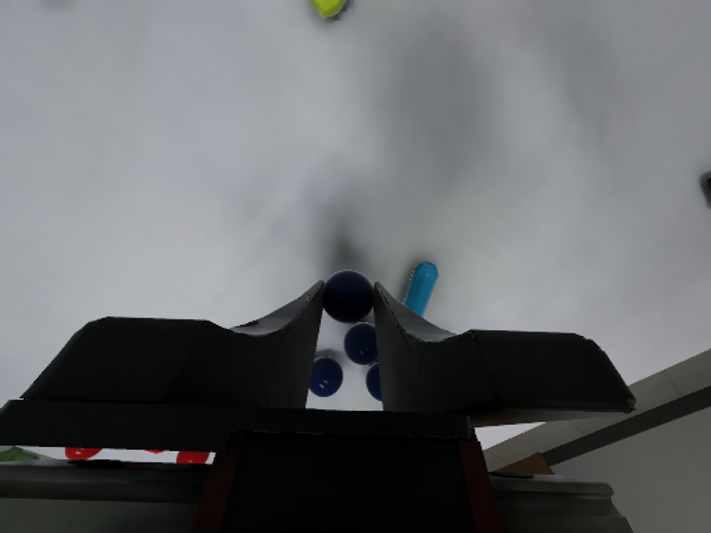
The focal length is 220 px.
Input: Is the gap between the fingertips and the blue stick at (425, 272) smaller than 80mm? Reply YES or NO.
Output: YES
